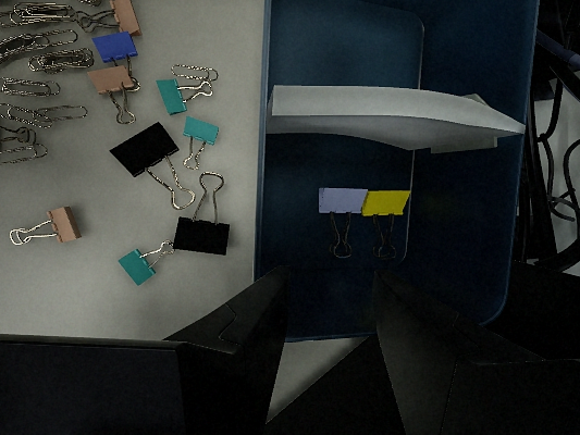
The z-distance from the camera to the black binder clip near <213, 236> is 222 mm.
Looking through the camera, the spot at pixel <382, 64> is about 240 mm away.
Depth-wise, of the blue binder clip near <119, 41> and the spot at pixel <374, 90>, the nearer is the spot at pixel <374, 90>.
Looking through the camera, the peach binder clip near <111, 82> is about 201 mm away.
The teal binder clip near <205, 129> is at a depth of 216 mm.
